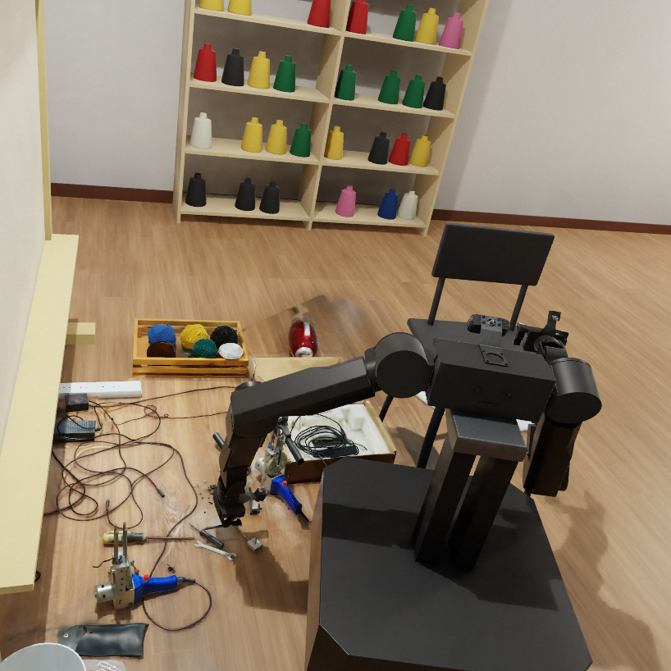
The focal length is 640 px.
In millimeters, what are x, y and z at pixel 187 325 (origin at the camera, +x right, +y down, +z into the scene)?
(-605, -42, 2587)

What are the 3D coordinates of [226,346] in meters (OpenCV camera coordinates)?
(-0.423, 0.043, 2.469)

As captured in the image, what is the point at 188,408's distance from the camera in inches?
90.31

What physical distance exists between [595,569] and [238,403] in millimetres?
1280

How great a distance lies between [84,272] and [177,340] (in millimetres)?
730

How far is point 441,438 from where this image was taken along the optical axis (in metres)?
2.422

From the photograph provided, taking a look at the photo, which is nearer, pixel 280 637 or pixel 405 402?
pixel 280 637

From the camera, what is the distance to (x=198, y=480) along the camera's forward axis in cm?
200.8

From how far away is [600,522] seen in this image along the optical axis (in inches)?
86.15

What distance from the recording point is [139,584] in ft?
5.221

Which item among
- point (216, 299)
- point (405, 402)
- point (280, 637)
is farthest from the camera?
point (216, 299)

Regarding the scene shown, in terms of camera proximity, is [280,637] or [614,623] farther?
[614,623]

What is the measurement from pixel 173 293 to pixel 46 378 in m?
1.424

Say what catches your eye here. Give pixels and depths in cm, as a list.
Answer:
- red handheld vacuum cleaner (308, 340): 261.0 cm
- black pouch (103, 635): 150.3 cm
- tufting gun (270, 473): 197.6 cm

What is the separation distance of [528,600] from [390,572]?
1.084ft

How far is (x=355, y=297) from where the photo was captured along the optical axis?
3.306 m

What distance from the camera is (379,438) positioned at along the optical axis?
2210 millimetres

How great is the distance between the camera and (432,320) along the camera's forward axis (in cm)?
215.9
